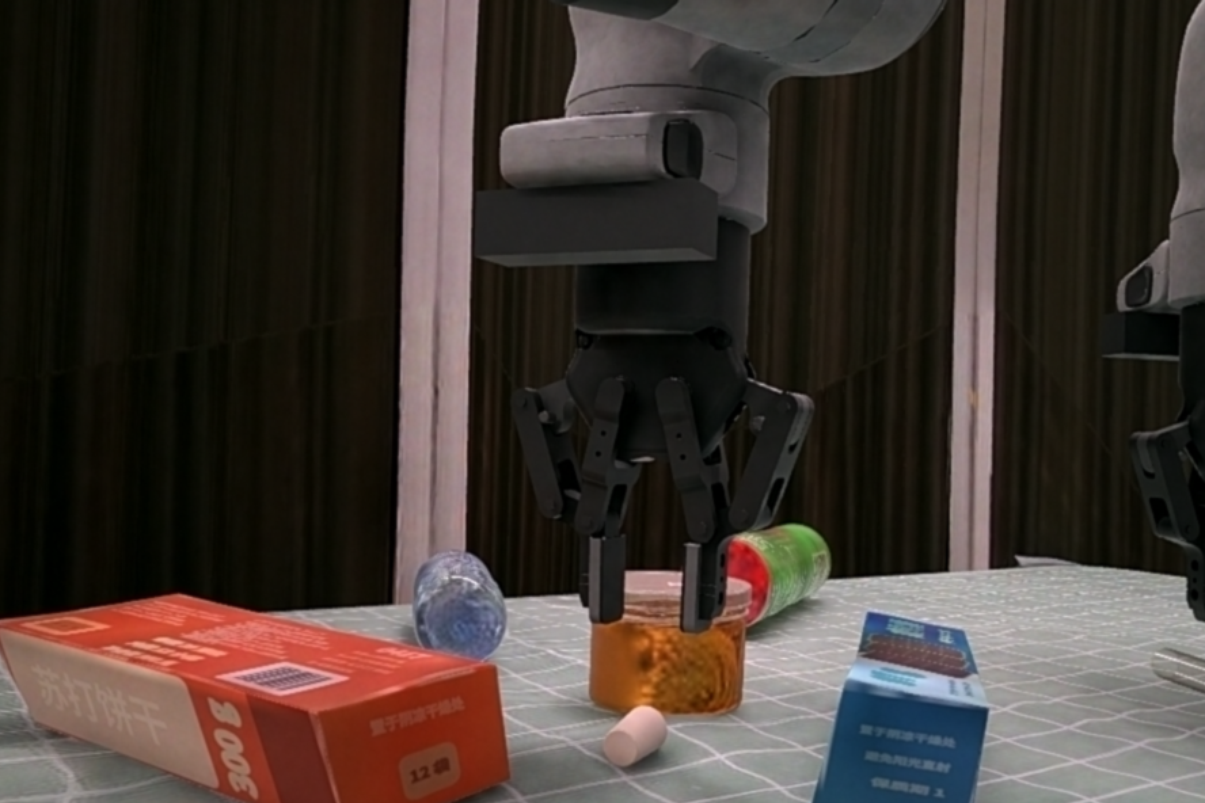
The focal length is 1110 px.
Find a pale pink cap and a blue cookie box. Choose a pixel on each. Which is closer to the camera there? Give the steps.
Pale pink cap: pixel (635, 739), depth: about 44.9 cm
Blue cookie box: pixel (875, 738), depth: about 38.7 cm
Comparison: 38.7 < 44.9
Answer: blue cookie box
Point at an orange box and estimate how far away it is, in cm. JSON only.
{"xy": [250, 693], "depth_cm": 37.9}
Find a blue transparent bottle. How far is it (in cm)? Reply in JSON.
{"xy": [443, 596], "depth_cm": 61.6}
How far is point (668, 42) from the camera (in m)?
0.439
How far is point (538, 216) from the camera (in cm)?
41.4
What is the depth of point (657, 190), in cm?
39.6
